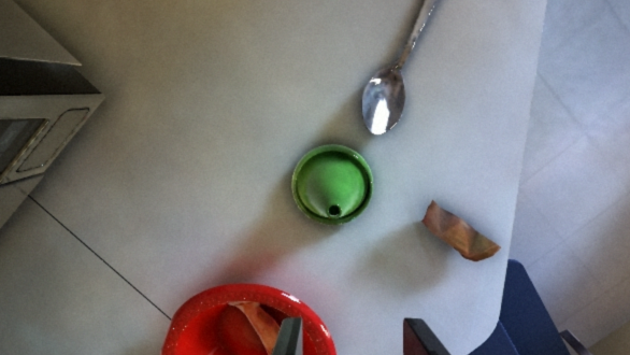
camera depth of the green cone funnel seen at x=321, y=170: 28 centimetres
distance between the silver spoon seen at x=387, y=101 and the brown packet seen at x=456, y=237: 13 centimetres
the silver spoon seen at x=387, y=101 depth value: 29 centimetres
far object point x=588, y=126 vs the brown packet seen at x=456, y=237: point x=588, y=126
